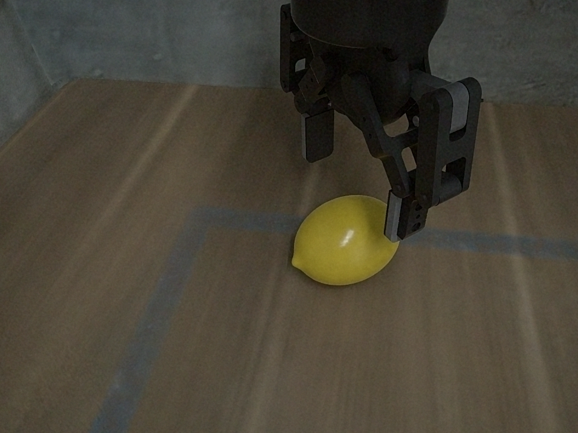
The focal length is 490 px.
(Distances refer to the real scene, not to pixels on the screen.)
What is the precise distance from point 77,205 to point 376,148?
1.003 feet

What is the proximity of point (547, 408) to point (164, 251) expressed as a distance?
289 mm

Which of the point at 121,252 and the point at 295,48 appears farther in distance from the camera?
the point at 121,252

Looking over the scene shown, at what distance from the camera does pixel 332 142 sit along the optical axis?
343 mm

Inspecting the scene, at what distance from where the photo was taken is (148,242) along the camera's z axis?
0.403 meters

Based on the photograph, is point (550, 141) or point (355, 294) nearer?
point (355, 294)

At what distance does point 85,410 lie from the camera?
0.987ft

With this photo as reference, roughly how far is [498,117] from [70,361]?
1.510 ft

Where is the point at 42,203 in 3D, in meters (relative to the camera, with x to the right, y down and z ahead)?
(-0.225, -0.012, 0.443)

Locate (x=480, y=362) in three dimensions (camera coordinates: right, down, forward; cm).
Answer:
(12.3, 9.4, 31.4)

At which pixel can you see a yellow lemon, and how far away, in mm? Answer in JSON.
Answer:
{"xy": [358, 246], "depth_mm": 323}

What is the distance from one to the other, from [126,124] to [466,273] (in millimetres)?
382

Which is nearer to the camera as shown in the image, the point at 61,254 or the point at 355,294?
the point at 355,294

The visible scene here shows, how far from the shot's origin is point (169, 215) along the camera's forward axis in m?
0.425

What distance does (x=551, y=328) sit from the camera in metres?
0.329

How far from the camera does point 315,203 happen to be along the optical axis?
42.9 centimetres

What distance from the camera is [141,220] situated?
0.422m

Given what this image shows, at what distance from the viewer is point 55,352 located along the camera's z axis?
1.088ft
